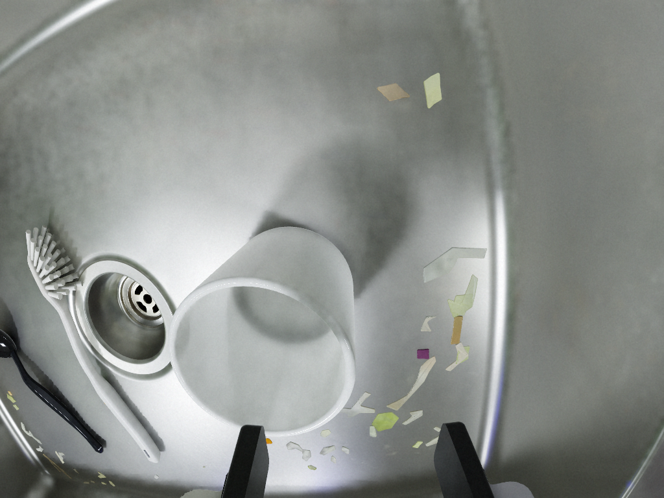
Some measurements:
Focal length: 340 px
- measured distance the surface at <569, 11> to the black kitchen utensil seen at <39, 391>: 527 mm
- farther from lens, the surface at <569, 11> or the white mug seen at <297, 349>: the white mug seen at <297, 349>
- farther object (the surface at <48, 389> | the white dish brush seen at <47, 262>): the surface at <48, 389>
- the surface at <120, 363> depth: 260 mm
